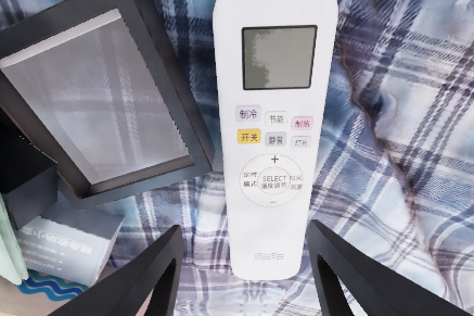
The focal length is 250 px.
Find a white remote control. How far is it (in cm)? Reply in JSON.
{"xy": [266, 203], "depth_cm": 12.2}
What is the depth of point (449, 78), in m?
0.10
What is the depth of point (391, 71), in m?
0.10
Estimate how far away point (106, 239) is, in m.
0.13
